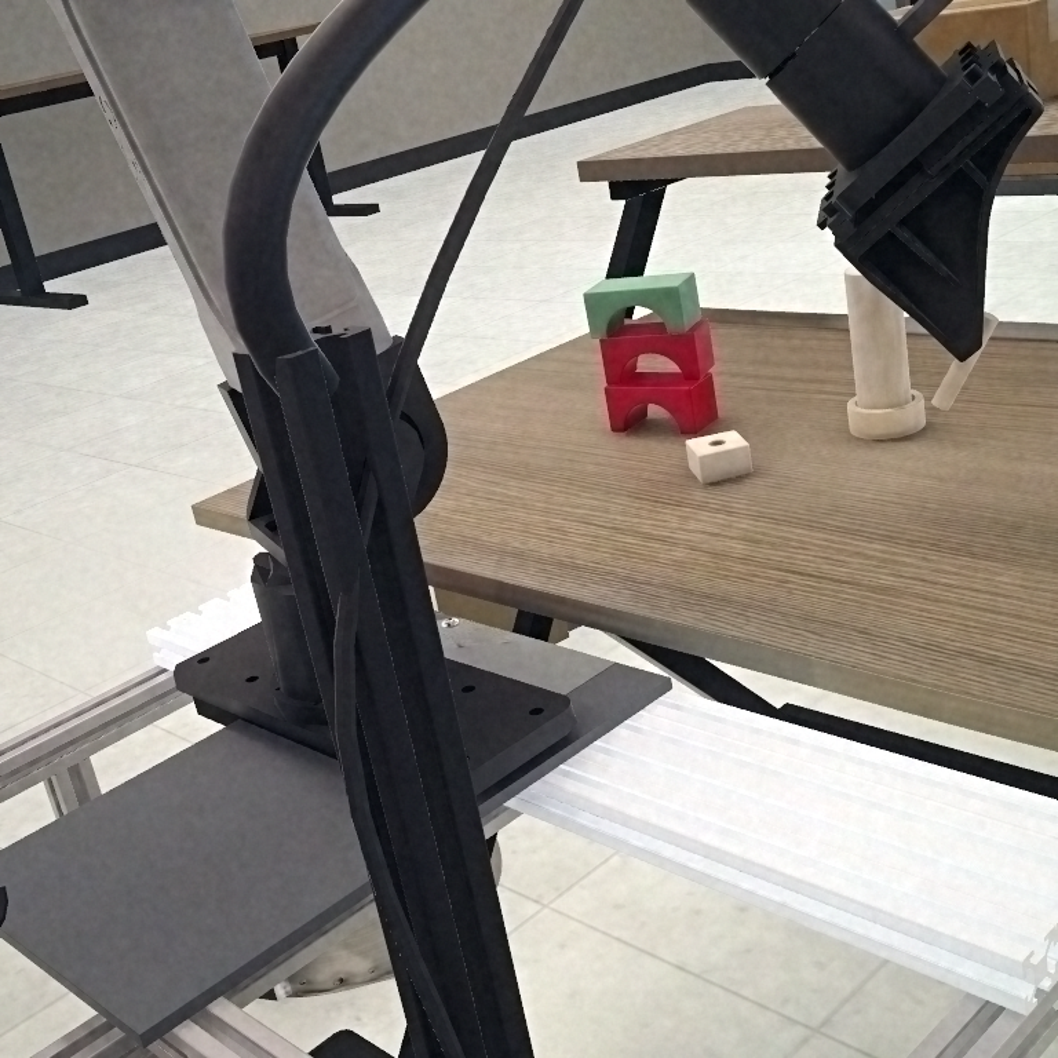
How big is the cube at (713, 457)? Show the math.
Real size ≈ 3.6 cm
Edge pixels: (688, 463), (749, 450)
Size in pixels = √((749 − 688)² + (463 − 450)²) = 62 px
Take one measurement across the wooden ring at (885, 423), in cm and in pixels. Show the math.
Real size ≈ 4.1 cm
Edge pixels: (848, 419), (924, 412)
Size in pixels = √((924 − 848)² + (419 − 412)²) = 76 px
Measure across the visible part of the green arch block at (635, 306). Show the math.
Real size ≈ 6.7 cm
Edge pixels: (585, 311), (698, 301)
Size in pixels = √((698 − 585)² + (311 − 301)²) = 113 px
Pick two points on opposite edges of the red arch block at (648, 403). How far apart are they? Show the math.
Real size ≈ 6.7 cm
Edge pixels: (606, 403), (716, 403)
Size in pixels = 716 − 606 = 110 px
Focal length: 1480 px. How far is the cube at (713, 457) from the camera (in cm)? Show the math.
Depth = focal length × real size / size in pixels = 1480 × 3.6 / 62 = 85.9 cm
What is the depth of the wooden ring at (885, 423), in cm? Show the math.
Depth = focal length × real size / size in pixels = 1480 × 4.1 / 76 = 79.8 cm
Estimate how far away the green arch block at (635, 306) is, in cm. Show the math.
Depth = focal length × real size / size in pixels = 1480 × 6.7 / 113 = 87.8 cm
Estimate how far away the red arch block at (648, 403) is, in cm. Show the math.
Depth = focal length × real size / size in pixels = 1480 × 6.7 / 110 = 90.1 cm
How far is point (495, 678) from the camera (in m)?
0.608
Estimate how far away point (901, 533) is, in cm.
69.3
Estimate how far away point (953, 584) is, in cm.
63.4
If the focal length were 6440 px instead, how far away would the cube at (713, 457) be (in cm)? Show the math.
Depth = focal length × real size / size in pixels = 6440 × 3.6 / 62 = 373.9 cm
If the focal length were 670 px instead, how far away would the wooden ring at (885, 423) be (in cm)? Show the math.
Depth = focal length × real size / size in pixels = 670 × 4.1 / 76 = 36.1 cm
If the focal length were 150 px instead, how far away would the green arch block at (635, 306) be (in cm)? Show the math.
Depth = focal length × real size / size in pixels = 150 × 6.7 / 113 = 8.9 cm
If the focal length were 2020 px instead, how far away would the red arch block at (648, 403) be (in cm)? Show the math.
Depth = focal length × real size / size in pixels = 2020 × 6.7 / 110 = 123.0 cm
